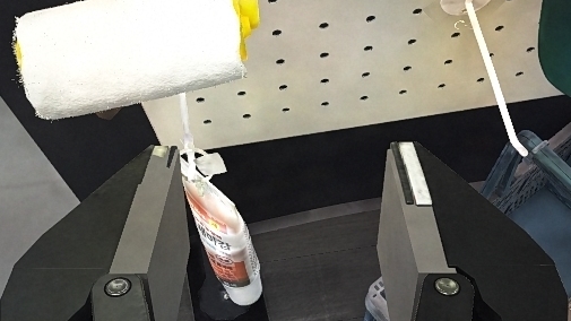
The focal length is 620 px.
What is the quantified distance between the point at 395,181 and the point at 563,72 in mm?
204

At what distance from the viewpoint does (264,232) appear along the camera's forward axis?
747mm

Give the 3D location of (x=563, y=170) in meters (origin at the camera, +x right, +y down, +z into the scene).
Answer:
(0.209, 0.007, 0.469)

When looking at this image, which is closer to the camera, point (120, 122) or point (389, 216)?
point (389, 216)

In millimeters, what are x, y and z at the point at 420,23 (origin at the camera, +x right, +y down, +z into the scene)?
(85, -86, 393)

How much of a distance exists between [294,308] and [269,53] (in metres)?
0.383

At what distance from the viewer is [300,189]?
0.703 m

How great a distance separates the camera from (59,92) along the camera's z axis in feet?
0.759

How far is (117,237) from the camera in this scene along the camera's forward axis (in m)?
0.106

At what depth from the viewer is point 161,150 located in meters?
0.128

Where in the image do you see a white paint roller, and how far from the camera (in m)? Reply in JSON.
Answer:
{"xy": [128, 45], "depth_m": 0.226}

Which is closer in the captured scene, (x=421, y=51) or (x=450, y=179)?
(x=450, y=179)

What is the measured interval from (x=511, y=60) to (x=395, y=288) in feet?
1.199

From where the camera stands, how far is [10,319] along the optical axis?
0.297 feet

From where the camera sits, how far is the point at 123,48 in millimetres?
226

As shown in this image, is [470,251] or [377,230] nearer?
[470,251]

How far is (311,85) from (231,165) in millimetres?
211

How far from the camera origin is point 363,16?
0.380m
